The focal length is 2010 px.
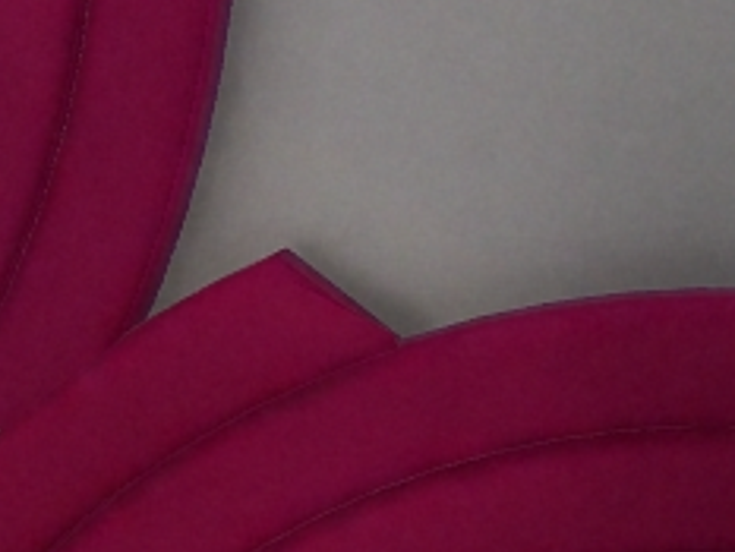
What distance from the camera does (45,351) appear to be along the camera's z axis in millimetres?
117

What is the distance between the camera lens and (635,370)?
111 mm

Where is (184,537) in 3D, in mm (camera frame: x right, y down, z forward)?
(-11, 15, 117)

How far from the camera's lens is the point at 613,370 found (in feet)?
0.366

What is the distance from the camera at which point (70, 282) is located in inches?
4.58

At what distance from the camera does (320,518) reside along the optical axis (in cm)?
11.6

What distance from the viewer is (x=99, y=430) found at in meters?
0.117

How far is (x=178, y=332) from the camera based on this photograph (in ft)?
0.378

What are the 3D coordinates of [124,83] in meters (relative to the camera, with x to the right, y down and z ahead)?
(-0.014, -0.011, 0.114)

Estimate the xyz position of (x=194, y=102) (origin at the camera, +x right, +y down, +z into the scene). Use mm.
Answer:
(-10, -10, 114)

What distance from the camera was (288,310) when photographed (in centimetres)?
11.4

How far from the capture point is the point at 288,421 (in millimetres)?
115
